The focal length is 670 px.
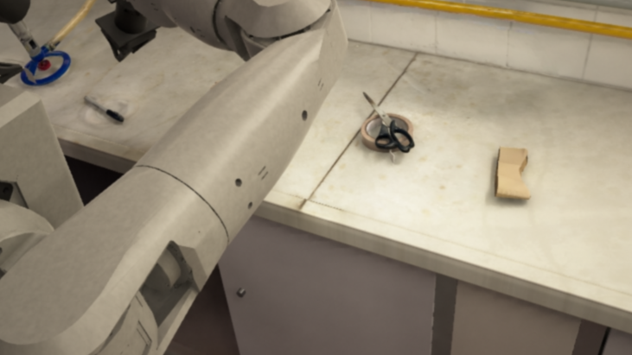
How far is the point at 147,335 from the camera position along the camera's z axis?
549 millimetres

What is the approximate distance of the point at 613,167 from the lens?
1.13 metres

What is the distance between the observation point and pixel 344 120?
4.255 ft

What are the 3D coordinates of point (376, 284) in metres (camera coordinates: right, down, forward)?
(0.105, 0.185, 1.158)

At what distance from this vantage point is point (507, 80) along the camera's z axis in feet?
4.47

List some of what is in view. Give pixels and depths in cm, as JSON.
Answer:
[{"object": "folded brown paper", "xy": [505, 187], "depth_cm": 107.7}, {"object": "black-handled scissors", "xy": [387, 122], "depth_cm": 123.5}, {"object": "laboratory gas burner", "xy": [31, 47], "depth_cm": 145.1}, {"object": "beige tape roll", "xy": [367, 139], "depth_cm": 121.1}]

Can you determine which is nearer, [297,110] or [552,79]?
[297,110]

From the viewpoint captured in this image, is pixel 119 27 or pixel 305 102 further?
pixel 119 27

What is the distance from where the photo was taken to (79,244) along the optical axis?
535 mm

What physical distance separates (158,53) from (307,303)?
685 millimetres

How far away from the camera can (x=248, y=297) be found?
1384 mm

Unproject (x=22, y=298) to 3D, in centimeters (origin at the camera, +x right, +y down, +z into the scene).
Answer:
(-22.0, 9.1, 50.6)

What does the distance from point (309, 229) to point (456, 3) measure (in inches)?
22.76

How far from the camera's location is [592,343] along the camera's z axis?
1.00 meters

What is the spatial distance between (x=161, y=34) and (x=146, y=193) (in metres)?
1.15

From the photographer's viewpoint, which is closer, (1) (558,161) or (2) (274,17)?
(2) (274,17)

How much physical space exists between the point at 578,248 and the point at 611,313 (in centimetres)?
11.7

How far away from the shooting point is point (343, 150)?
1.22 meters
